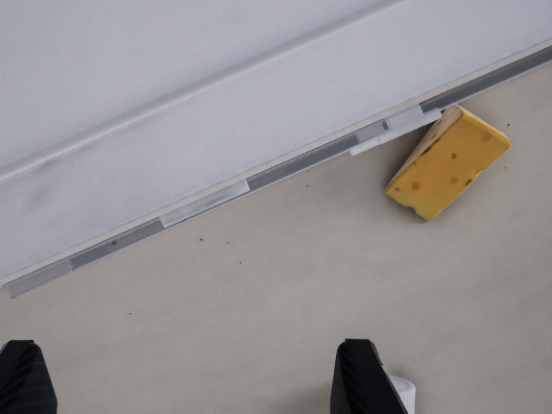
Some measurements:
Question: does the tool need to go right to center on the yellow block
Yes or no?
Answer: yes

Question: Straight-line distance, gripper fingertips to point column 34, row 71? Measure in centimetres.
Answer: approximately 7.3 centimeters

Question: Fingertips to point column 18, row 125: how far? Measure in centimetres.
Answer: approximately 6.5 centimeters

